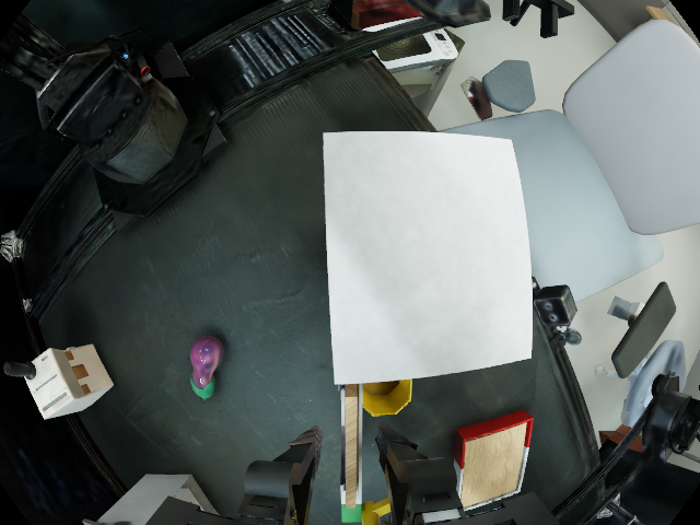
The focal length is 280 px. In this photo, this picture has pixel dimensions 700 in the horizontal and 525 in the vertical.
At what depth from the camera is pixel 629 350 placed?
0.355 m

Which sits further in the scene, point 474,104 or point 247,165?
point 474,104

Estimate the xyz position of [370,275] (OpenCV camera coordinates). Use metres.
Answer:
(0.010, 0.006, 0.140)

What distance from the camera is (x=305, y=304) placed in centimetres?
30.8

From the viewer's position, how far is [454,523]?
0.219 ft

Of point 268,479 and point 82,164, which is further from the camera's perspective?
point 82,164

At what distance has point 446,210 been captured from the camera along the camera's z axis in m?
0.143

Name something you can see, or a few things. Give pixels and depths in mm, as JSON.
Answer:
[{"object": "tray", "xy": [504, 423], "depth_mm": 282}, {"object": "purple eggplant toy", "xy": [200, 358], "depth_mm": 266}]

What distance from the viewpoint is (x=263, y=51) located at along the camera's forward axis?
32.8 cm

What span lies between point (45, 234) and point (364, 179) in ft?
1.940

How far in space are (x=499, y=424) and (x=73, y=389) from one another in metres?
0.534

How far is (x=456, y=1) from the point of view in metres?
0.287

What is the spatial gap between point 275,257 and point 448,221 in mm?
216

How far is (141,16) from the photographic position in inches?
9.25

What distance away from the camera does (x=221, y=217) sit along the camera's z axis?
0.312 metres

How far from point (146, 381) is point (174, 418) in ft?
0.210

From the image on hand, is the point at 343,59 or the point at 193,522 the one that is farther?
the point at 343,59

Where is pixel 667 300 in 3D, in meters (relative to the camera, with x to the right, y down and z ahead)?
(0.753, 0.089, 0.364)
